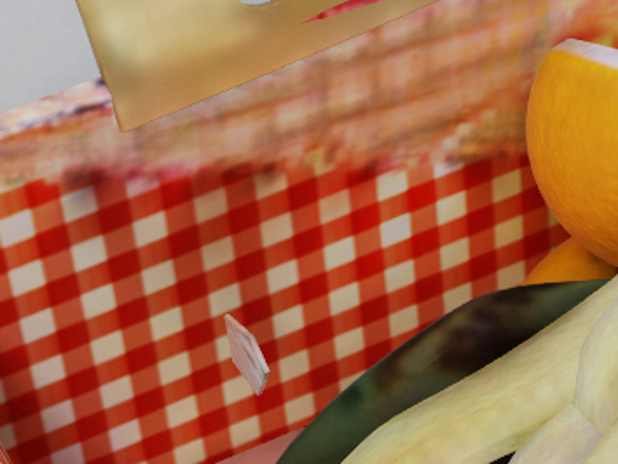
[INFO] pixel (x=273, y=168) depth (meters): 0.447
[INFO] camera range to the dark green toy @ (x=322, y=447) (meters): 0.419
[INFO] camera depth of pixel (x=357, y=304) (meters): 0.478
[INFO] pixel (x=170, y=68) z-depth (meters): 0.423
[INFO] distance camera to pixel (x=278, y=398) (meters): 0.485
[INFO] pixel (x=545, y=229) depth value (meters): 0.488
